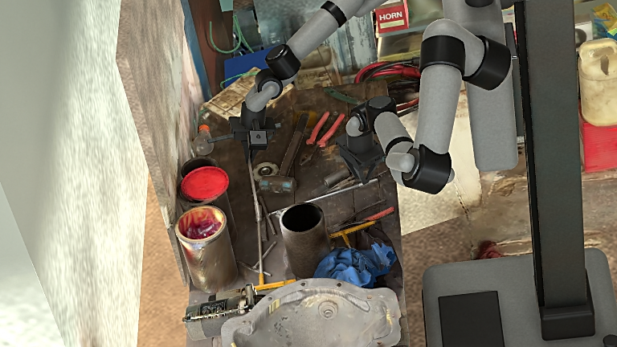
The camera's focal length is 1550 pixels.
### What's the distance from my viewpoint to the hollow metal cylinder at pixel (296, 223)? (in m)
About 3.35 metres

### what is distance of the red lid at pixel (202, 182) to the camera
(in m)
About 3.37 metres

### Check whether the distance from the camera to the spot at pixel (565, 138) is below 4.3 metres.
Yes

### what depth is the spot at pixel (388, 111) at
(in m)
About 3.15 metres

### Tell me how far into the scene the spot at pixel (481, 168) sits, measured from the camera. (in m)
About 3.35 metres

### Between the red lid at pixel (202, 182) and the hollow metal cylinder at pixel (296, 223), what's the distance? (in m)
About 0.22 metres

